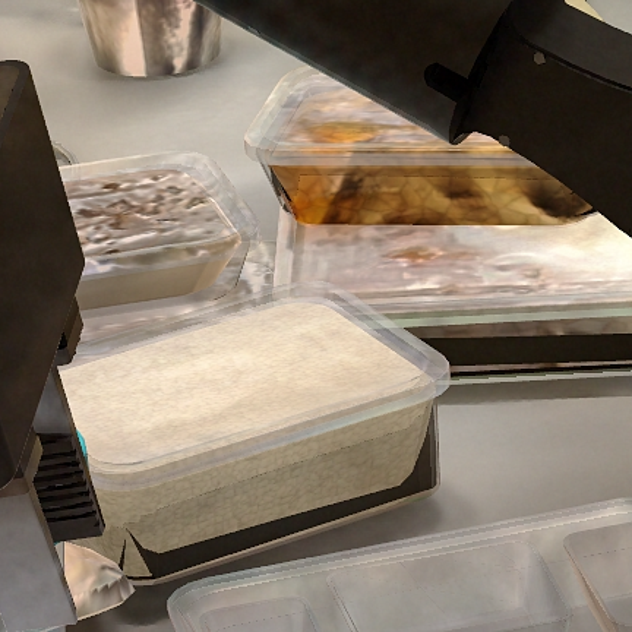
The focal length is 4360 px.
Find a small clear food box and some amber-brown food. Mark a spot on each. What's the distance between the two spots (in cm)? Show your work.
Small clear food box: pixel (284, 174), depth ≈ 189.4 cm
Amber-brown food: pixel (354, 190), depth ≈ 189.3 cm
Difference across the image ≈ 3.1 cm
Depth difference = 189.4 - 189.3 = 0.1 cm
Distance = √(difference across the image² + depth difference²) = √(3.1² + 0.1²) = 3.1 cm
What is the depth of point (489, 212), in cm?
188.8
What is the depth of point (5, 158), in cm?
135.4
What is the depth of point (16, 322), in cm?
134.3
